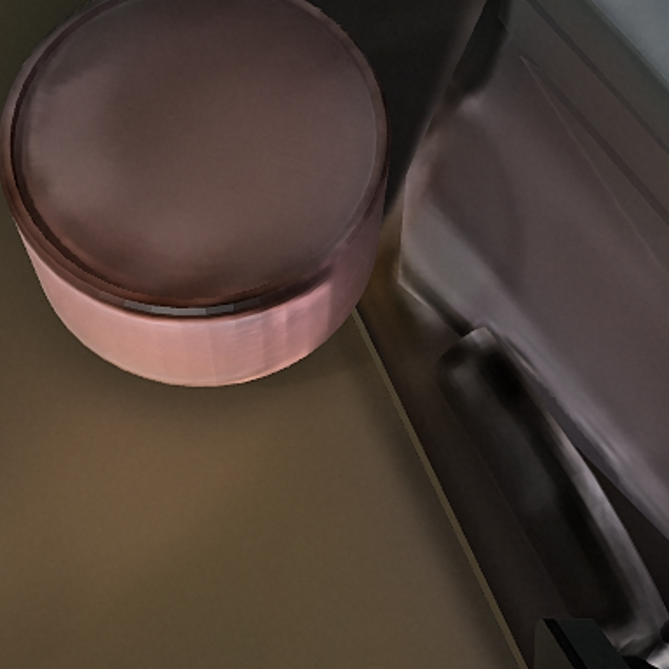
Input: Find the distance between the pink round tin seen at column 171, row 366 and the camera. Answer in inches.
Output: 10.2 inches
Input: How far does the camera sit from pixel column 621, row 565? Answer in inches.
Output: 10.1 inches
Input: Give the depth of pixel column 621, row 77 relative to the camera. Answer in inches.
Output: 8.9 inches
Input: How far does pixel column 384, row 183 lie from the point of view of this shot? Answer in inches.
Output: 9.6 inches
